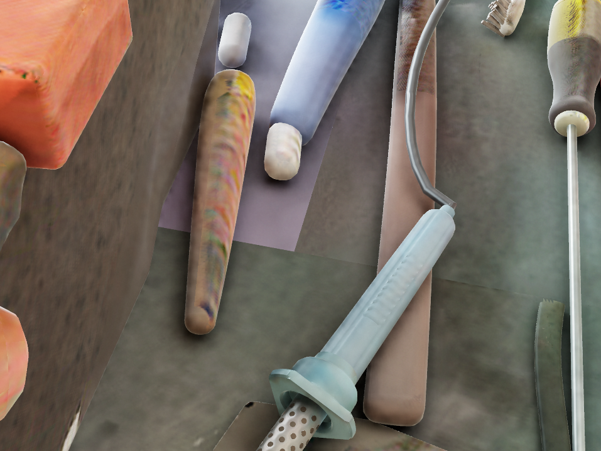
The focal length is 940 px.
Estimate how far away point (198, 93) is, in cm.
46.3
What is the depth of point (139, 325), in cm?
39.2
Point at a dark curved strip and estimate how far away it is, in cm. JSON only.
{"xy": [551, 391], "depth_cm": 37.8}
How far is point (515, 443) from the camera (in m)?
0.366
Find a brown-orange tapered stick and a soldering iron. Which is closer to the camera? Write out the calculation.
Brown-orange tapered stick: at (213, 216), depth ≈ 41.0 cm
Soldering iron: at (314, 401), depth ≈ 33.4 cm
Depths: 33.4 < 41.0
Closer: soldering iron
